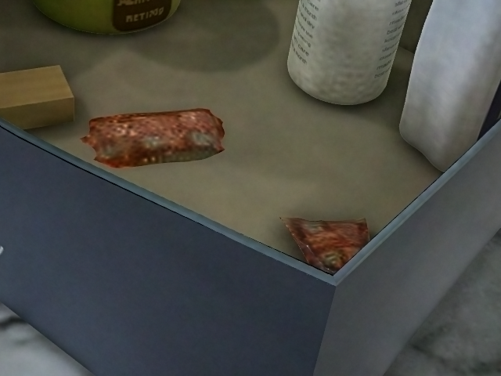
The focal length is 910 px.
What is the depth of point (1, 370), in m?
0.329
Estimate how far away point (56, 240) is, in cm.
28.0
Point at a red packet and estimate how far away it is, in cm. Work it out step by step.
Location: (167, 138)
Edge pixels: (88, 144), (224, 131)
Apparent span = √((224 - 88)² + (144 - 131)²) = 137 px
Real span ≈ 6.4 cm
Distance = focal length · real span / apparent span = 910 · 6.4 / 137 = 42.5 cm
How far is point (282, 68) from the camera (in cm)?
47.7
